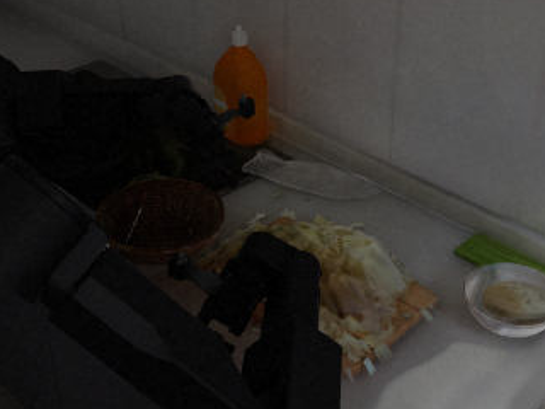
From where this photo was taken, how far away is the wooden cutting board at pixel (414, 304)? Its depth is about 1.42 m.
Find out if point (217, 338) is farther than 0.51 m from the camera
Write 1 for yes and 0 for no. 1
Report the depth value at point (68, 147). About 2.30 m from the camera.
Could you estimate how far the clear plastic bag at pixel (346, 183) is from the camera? Looks like 1.75 m.
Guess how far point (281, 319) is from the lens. Around 1.08 m.
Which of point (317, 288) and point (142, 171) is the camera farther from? It would be point (142, 171).
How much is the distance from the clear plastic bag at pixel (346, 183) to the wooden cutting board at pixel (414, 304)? Around 0.39 m.
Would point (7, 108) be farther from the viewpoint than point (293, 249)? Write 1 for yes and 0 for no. 1
